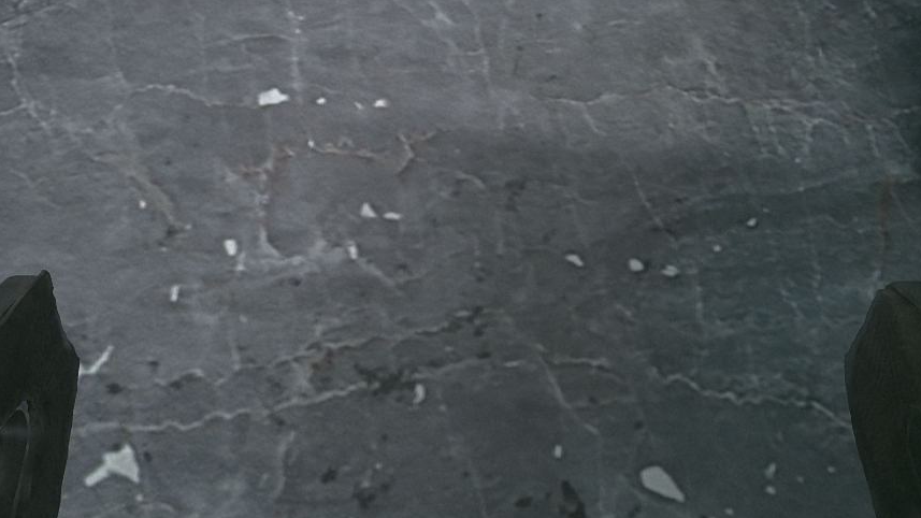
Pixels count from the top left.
### Looking at this frame, should the TCP go left to align with the point at (209, 171)?
[1] Yes [2] No
[1]

### How far ahead along the tool axis is the point at (169, 284) from the TCP?
[1] 10.8 centimeters [2] 7.1 centimeters
[2]

### Find: distance between gripper tips and the point at (478, 500).
[1] 9.1 centimeters [2] 21.7 centimeters [3] 5.9 centimeters [4] 14.1 centimeters
[1]

### Looking at the image, does the point at (169, 284) sit to the right of the end effector?
[1] No [2] Yes
[1]

### What is the projected distance from the fingertips to the point at (209, 171) along the approach direction?
[1] 13.9 centimeters [2] 9.5 centimeters
[2]

